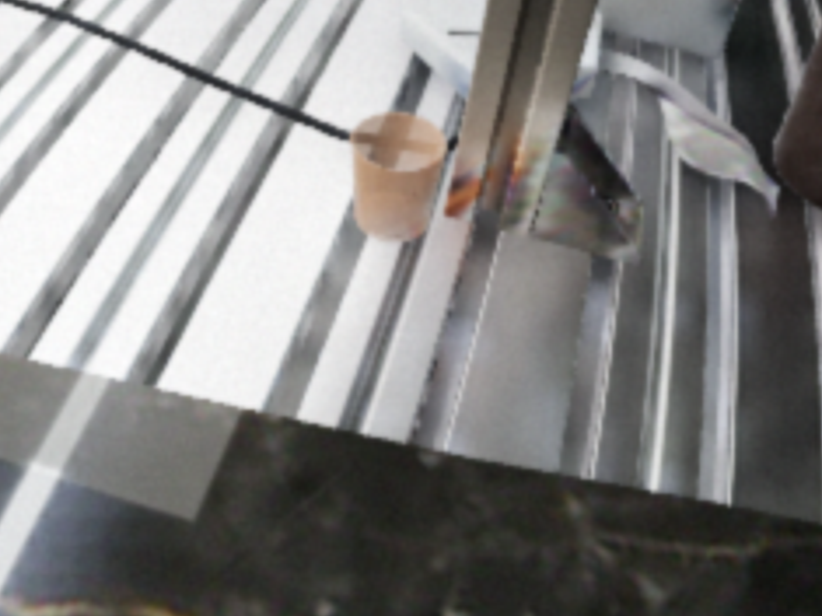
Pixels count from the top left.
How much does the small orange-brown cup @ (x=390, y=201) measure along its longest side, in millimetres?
The span of the small orange-brown cup @ (x=390, y=201) along its longest direction is 40 millimetres.

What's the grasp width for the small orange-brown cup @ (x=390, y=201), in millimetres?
The small orange-brown cup @ (x=390, y=201) has a width of 26 millimetres.

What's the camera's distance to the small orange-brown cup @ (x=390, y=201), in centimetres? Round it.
The small orange-brown cup @ (x=390, y=201) has a depth from the camera of 27 centimetres.

